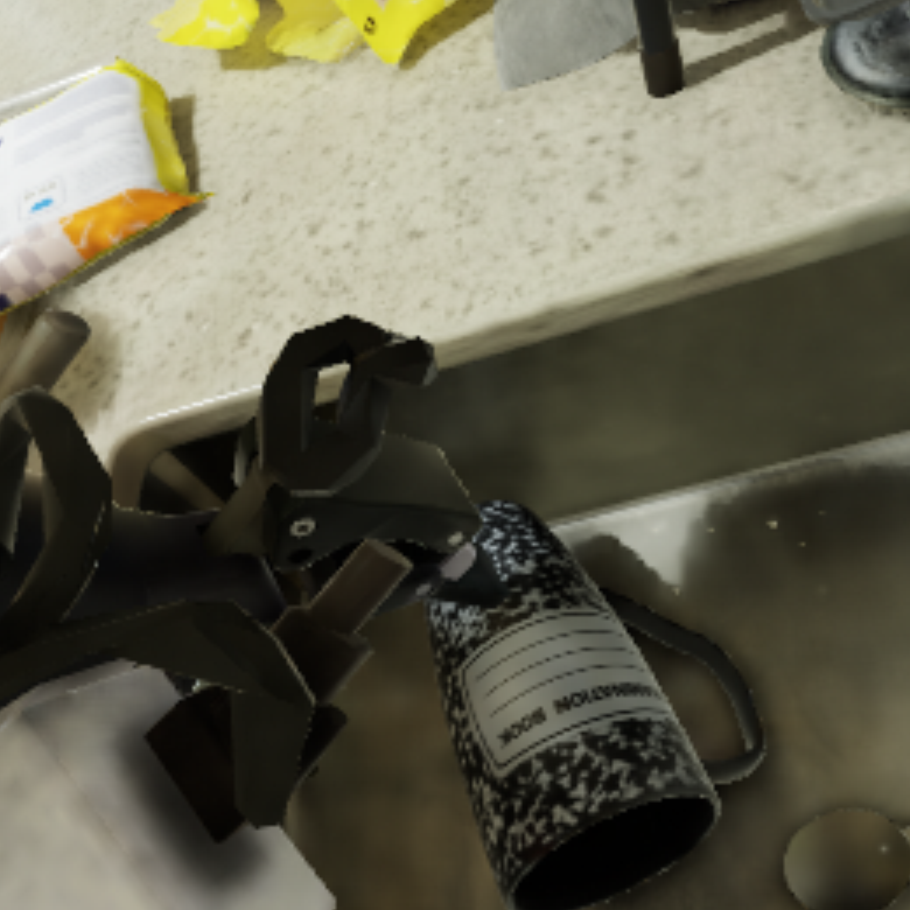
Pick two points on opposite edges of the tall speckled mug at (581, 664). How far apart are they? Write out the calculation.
Actual size ≈ 15.8 cm
Edges: (531, 511), (653, 878)
Size in pixels = √((653 - 531)² + (878 - 511)²) = 387 px
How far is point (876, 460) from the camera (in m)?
0.423
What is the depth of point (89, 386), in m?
0.385
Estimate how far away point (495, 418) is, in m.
0.385
